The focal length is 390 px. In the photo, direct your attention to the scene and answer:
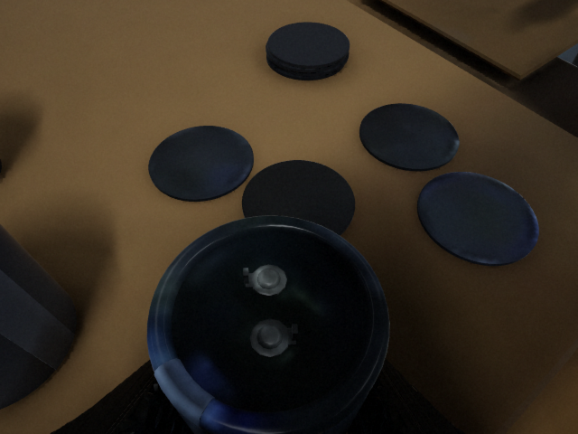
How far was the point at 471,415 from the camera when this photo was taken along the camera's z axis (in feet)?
0.327

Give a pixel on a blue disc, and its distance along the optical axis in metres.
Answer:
(496, 234), 0.131 metres

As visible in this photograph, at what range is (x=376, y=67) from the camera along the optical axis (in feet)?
0.640

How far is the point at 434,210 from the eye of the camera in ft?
0.450

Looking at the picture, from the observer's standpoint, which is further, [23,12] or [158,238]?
[23,12]

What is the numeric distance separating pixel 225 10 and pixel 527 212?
0.194m

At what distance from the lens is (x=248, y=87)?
0.606 ft

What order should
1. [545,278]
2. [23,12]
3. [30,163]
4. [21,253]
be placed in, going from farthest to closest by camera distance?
[23,12], [30,163], [545,278], [21,253]

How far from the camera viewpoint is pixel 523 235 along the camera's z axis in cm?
13.1

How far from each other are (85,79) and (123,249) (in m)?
0.105

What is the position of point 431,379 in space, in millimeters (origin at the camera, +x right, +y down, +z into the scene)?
(38, 43, 105)

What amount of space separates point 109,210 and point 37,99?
0.268ft

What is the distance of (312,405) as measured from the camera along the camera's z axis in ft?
0.173

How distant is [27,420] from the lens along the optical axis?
0.099 m

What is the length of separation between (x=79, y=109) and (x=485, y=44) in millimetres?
205

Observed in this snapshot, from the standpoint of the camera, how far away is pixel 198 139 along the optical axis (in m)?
0.159

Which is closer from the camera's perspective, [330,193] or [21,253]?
[21,253]

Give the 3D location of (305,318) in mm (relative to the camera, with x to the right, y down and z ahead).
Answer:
(3, 16, 62)
